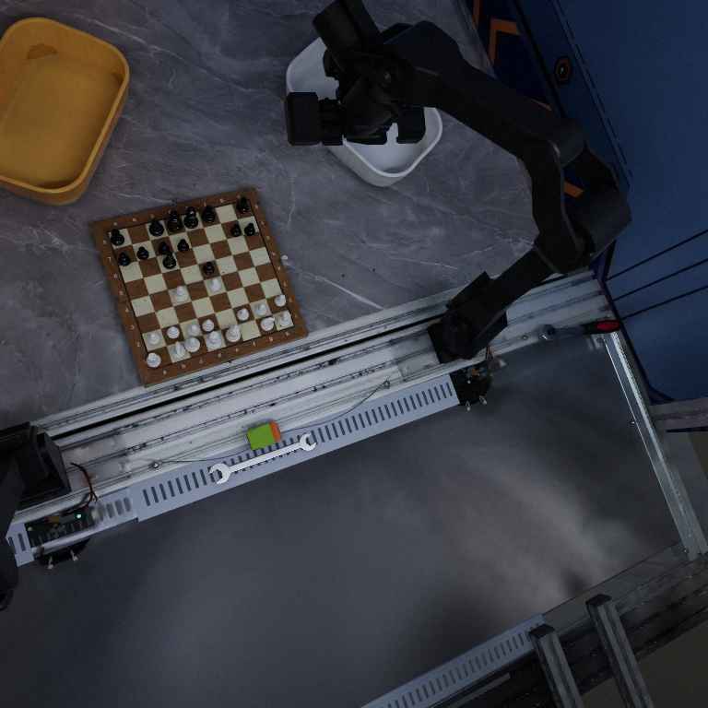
Depth-wise, of the spot at pixel (683, 341) and the spot at pixel (529, 260), the nearer is the spot at pixel (529, 260).
Out of the spot at pixel (450, 470) and the spot at pixel (241, 667), the one further from the camera is the spot at pixel (450, 470).
When the spot at pixel (64, 37) and the spot at pixel (666, 456) are compared by camera distance, the farther is the spot at pixel (666, 456).
